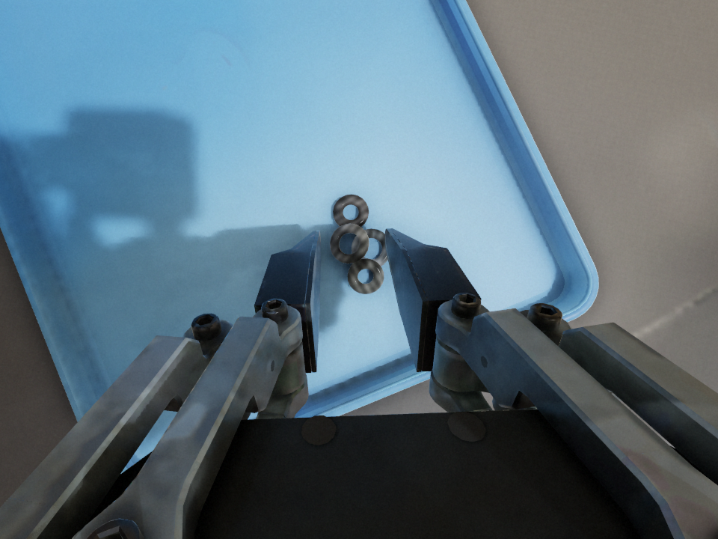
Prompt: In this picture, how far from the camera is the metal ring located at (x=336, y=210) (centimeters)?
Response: That's 14.6 cm.

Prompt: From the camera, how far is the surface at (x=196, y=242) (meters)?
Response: About 0.145 m from the camera.

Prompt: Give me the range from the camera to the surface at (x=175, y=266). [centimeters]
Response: Approximately 14.4 cm.

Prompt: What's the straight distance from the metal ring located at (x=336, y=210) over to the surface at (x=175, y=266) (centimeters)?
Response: Roughly 7.2 cm in a straight line.

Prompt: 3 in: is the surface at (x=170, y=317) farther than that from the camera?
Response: Yes.

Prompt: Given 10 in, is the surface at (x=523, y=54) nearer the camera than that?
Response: Yes.

